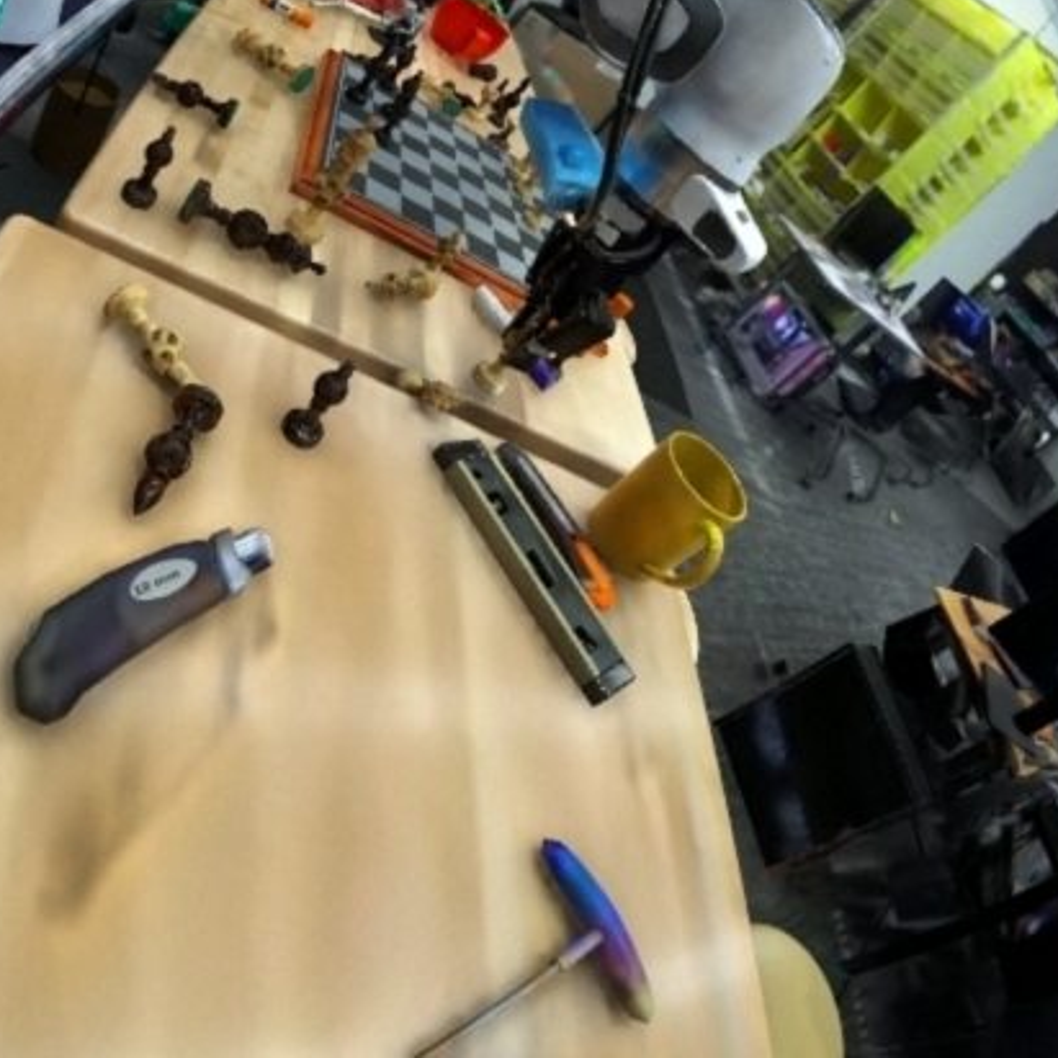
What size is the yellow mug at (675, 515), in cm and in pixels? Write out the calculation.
True size ≈ 12.8 cm
Endpoints: (618, 573), (728, 463)
Size in pixels = √((728 - 618)² + (573 - 463)²) = 156 px
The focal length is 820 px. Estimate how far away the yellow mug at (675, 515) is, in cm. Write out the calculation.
Distance = focal length · true size / size in pixels = 820 · 12.8 / 156 = 67.3 cm
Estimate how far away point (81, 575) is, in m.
0.366
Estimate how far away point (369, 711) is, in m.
0.423
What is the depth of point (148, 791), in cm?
32.0
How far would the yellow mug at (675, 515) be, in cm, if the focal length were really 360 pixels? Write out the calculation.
Distance = focal length · true size / size in pixels = 360 · 12.8 / 156 = 29.5 cm
